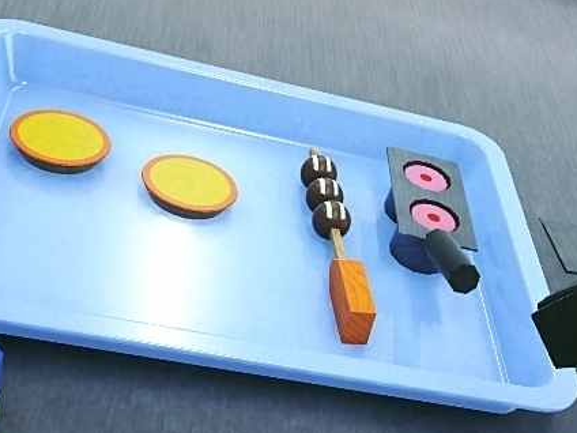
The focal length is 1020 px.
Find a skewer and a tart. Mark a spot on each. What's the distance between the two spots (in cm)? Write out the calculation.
Skewer: at (346, 283), depth ≈ 53.6 cm
Tart: at (195, 185), depth ≈ 58.0 cm
Difference across the image ≈ 10.4 cm
Depth difference = 58.0 - 53.6 = 4.4 cm
Total distance = sqrt(difference across the image^2 + depth difference^2) = sqrt(10.4^2 + 4.4^2) = 11.3 cm
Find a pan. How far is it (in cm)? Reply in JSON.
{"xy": [410, 243], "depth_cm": 59.3}
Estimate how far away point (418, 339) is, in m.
0.557
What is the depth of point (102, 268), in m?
0.521
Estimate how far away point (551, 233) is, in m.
0.685
